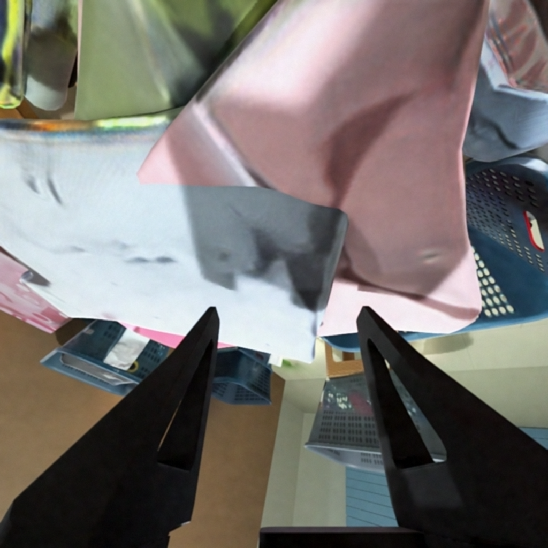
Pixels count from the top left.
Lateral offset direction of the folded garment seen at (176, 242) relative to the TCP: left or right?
That's left.

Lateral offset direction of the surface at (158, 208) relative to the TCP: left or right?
That's left.

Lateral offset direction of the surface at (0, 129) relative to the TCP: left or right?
That's left.

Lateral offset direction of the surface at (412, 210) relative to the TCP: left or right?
That's right.

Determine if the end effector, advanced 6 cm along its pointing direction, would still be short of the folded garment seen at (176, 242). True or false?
False.

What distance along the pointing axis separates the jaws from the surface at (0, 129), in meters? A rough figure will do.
Around 0.06 m to go.

